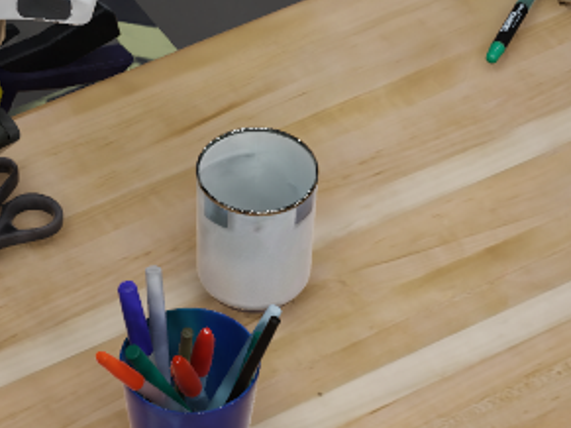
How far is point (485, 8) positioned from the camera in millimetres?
2128

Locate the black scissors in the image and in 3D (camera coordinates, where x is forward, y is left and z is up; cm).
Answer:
(0, 234), at (195.3, 18.0, -1.3)

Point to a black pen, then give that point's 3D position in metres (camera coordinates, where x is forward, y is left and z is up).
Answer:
(254, 366), at (1.747, 0.018, -0.086)

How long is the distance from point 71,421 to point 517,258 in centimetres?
31.0

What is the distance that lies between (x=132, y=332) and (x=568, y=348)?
0.979ft

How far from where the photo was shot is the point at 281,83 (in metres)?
2.072

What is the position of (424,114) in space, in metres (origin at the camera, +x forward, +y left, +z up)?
(2.054, -0.092, 0.066)

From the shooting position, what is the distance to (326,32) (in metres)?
2.108

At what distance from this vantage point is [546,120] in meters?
2.053

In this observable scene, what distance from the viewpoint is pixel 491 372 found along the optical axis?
1.898 m

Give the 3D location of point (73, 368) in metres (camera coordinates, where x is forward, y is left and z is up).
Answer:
(1.892, 0.130, -0.095)

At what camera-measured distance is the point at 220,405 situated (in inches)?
70.24

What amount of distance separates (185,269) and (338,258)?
0.320 ft

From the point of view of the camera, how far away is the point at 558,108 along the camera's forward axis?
2.061 metres

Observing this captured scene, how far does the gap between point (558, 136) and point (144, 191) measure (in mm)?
277

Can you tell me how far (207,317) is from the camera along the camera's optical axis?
1.801 meters
